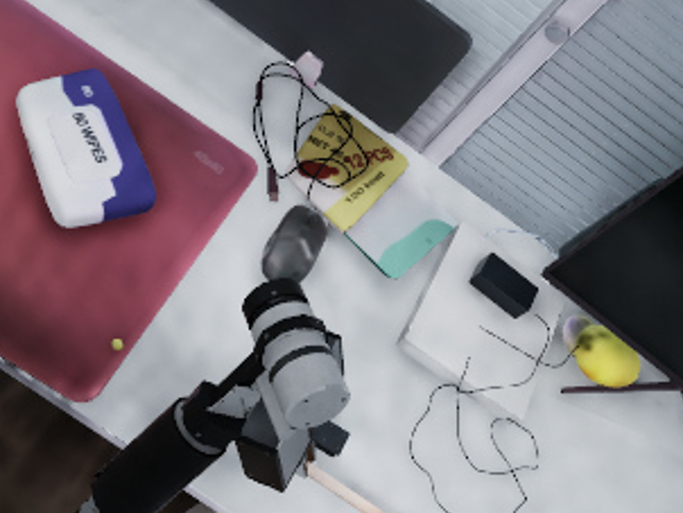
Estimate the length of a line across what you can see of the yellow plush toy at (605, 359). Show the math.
True size ≈ 12.4 cm
Edges: (563, 326), (632, 381)
Apparent size = √((632 − 563)² + (381 − 326)²) = 88 px
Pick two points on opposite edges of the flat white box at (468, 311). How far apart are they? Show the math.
True size ≈ 19.7 cm
Edges: (427, 282), (540, 361)
Apparent size = √((540 − 427)² + (361 − 282)²) = 138 px
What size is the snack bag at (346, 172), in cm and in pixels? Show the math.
True size ≈ 13.9 cm
Edges: (307, 135), (377, 200)
Apparent size = √((377 − 307)² + (200 − 135)²) = 96 px
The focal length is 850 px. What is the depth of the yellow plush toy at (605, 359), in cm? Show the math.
Distance from the camera = focal length × true size / apparent size = 850 × 12.4 / 88 = 119.8 cm
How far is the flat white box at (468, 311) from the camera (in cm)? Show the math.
Distance from the camera = focal length × true size / apparent size = 850 × 19.7 / 138 = 121.3 cm
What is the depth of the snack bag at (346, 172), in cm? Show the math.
Distance from the camera = focal length × true size / apparent size = 850 × 13.9 / 96 = 123.1 cm
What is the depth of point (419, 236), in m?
1.204
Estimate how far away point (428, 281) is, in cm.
119.5
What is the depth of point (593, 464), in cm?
119.0
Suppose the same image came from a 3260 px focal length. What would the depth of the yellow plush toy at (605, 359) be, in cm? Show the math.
Distance from the camera = focal length × true size / apparent size = 3260 × 12.4 / 88 = 459.4 cm
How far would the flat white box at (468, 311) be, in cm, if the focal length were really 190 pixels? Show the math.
Distance from the camera = focal length × true size / apparent size = 190 × 19.7 / 138 = 27.1 cm
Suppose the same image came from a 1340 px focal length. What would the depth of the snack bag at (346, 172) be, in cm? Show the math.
Distance from the camera = focal length × true size / apparent size = 1340 × 13.9 / 96 = 194.0 cm
